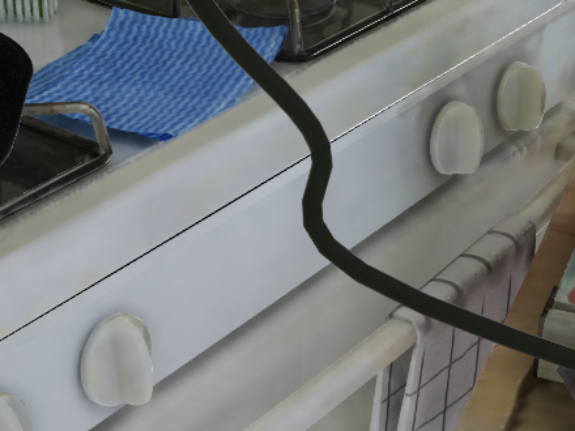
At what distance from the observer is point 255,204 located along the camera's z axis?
0.883 m

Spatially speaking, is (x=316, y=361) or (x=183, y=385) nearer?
(x=183, y=385)

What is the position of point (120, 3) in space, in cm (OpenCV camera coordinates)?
(-11.9, -15.2, 106.9)

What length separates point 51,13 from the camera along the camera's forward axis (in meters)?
1.056

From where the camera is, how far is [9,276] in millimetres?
739

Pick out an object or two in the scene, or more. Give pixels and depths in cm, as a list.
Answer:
- stove knob (122, 368): 79.2 cm

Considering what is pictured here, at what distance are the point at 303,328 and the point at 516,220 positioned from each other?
0.206m

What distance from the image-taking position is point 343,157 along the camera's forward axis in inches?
37.31

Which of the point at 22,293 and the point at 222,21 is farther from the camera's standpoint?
the point at 22,293

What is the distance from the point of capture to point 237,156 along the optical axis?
34.16 inches

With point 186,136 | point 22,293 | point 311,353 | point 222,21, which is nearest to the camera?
point 222,21

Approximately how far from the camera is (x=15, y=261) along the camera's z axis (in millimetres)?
744

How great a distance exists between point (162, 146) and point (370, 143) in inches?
6.71

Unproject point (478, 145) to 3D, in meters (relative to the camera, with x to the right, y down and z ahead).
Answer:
(0.131, -0.048, 1.027)

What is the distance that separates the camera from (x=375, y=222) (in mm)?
993

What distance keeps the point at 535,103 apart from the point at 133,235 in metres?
0.398

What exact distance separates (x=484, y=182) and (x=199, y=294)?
1.067 feet

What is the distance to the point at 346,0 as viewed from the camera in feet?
3.764
